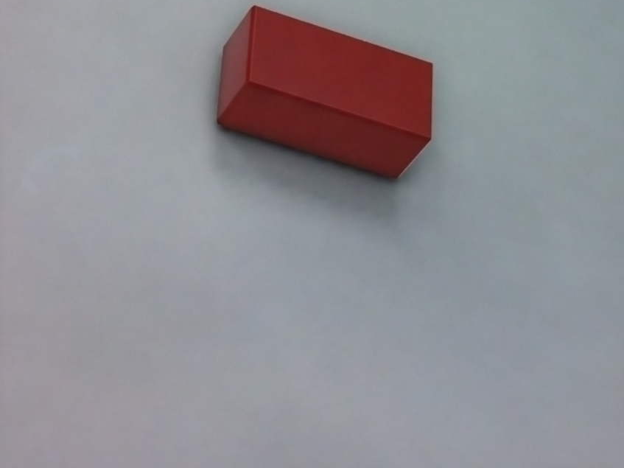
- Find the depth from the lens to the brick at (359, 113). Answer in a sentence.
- Judging by eye, the brick at (359, 113) is 430 mm from the camera.
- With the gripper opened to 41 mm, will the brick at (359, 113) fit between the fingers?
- yep
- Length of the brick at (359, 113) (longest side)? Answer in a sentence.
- The estimated length of the brick at (359, 113) is 43 mm.
